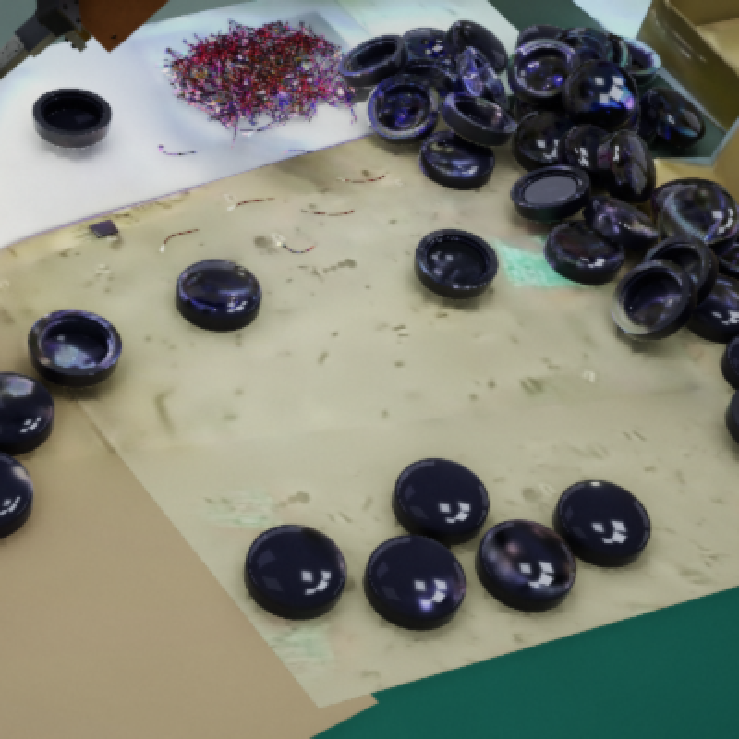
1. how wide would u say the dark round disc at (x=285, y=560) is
roughly 0.063 m
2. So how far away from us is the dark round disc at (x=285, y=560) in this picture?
Somewhere near 0.850 m.
